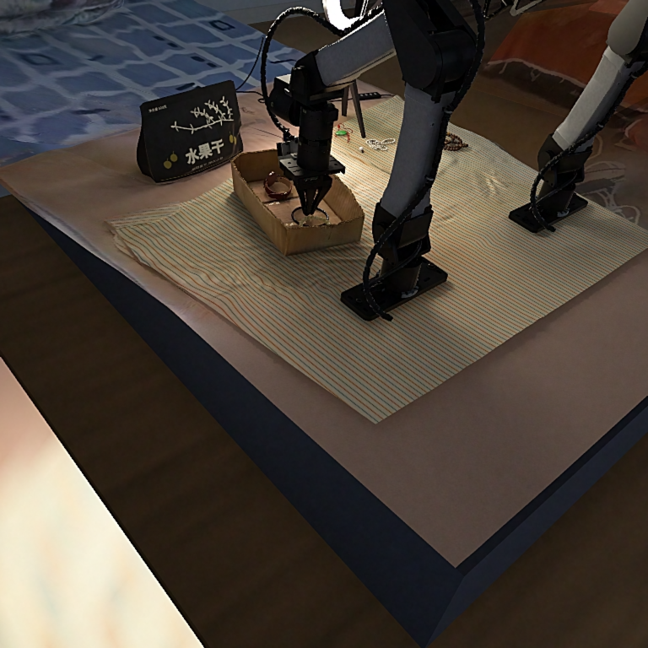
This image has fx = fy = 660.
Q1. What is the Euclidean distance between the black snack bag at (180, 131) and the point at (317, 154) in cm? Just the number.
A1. 30.3

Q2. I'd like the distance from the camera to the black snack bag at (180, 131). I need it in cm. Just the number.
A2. 125.3

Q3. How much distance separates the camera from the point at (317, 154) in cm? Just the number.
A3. 111.8

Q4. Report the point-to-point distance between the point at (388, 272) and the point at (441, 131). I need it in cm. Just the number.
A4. 23.0

